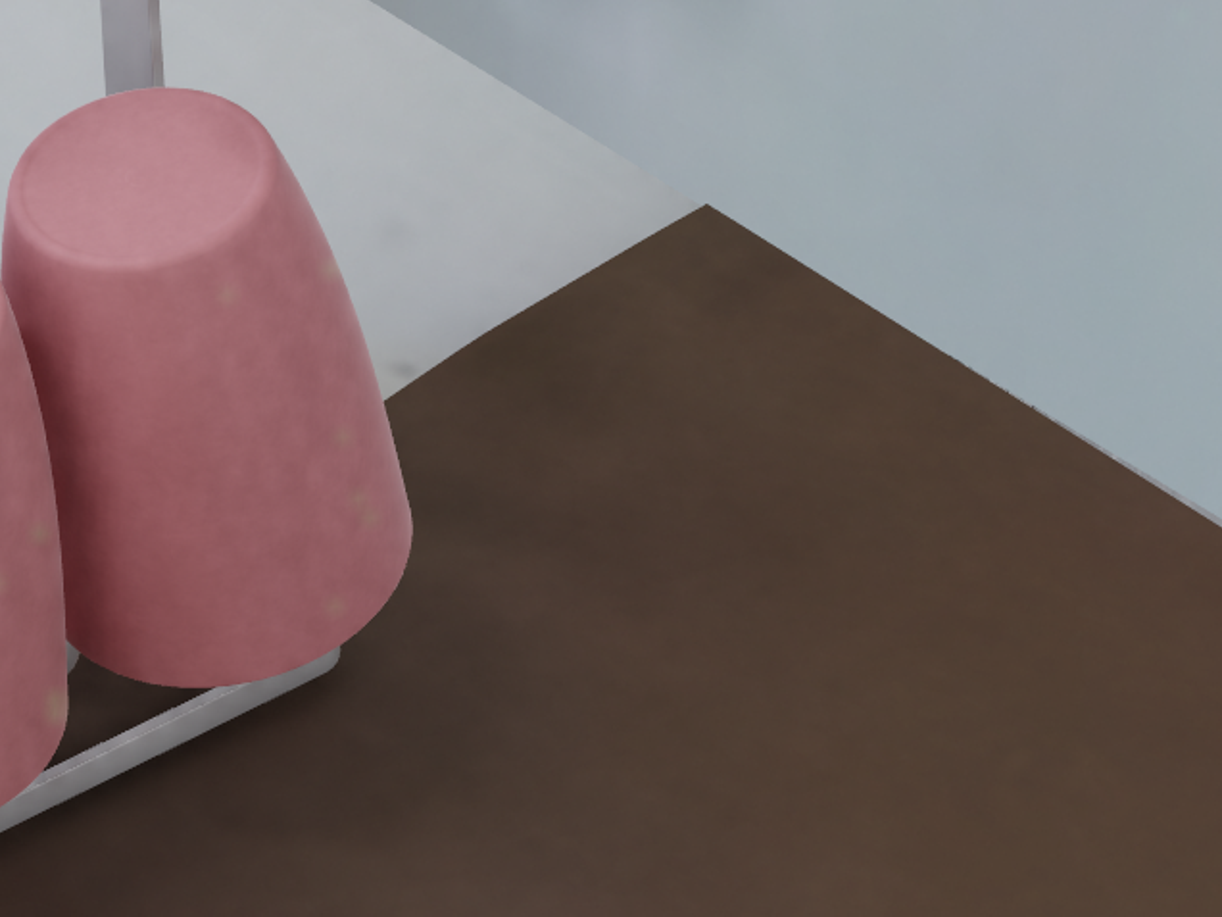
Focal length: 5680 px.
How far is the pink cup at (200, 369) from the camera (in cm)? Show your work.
Real size: about 12.2 cm
Edge pixels: (149, 88), (257, 680)
Apparent size = sqrt((257 - 149)^2 + (680 - 88)^2) = 602 px
Distance from the camera = focal length * real size / apparent size = 5680 * 12.2 / 602 = 115.1 cm
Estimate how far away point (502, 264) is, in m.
1.336
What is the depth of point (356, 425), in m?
1.127
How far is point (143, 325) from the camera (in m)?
1.086
